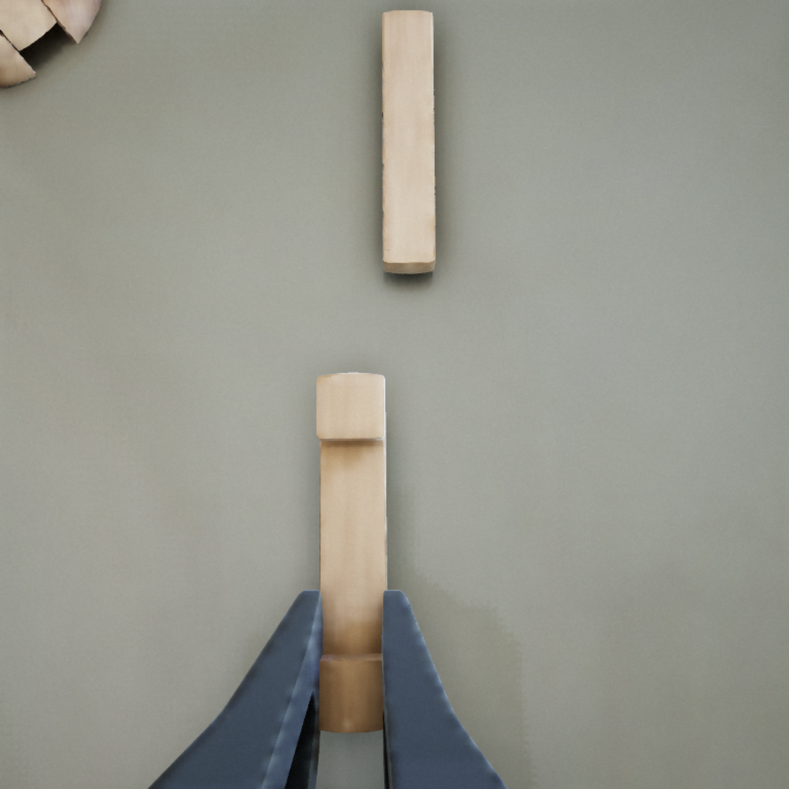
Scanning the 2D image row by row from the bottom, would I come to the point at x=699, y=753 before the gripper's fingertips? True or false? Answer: True
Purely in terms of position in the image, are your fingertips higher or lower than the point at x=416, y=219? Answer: Lower
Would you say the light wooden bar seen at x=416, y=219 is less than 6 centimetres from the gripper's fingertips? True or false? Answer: False
